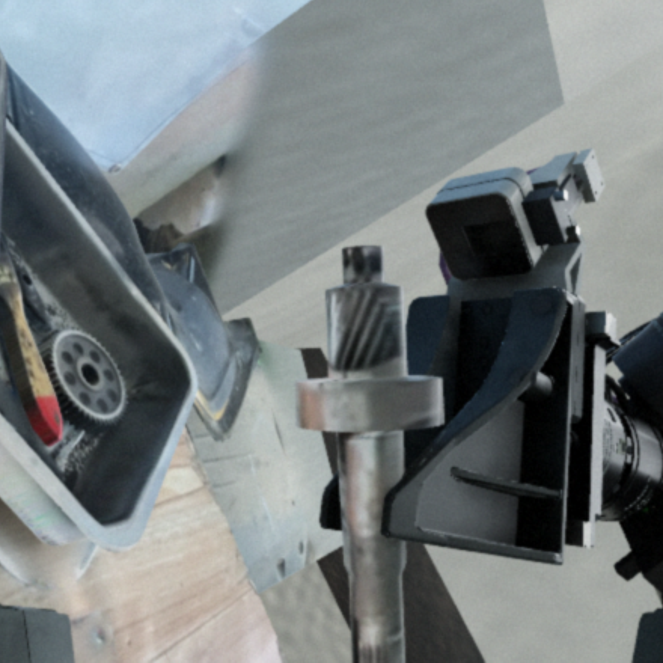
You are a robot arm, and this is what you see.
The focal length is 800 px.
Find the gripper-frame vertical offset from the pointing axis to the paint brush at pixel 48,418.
down: 0.144 m
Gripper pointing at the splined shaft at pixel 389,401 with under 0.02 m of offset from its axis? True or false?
false
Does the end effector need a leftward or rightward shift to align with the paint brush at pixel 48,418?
left
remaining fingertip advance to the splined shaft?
about 0.131 m
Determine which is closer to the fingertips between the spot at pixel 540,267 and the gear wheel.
the spot at pixel 540,267
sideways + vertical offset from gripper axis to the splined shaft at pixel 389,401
right: 0.021 m, down: 0.037 m
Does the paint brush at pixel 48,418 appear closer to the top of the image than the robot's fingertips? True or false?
true
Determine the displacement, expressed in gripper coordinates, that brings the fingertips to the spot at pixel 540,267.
right: 0.099 m, down: 0.031 m, forward: 0.247 m
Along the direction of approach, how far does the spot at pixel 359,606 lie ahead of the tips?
about 0.123 m
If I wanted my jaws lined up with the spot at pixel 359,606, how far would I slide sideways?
right: 0.013 m
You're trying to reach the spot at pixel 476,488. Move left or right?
right
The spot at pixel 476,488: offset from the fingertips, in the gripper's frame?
right: 0.056 m, down: 0.083 m, forward: 0.157 m
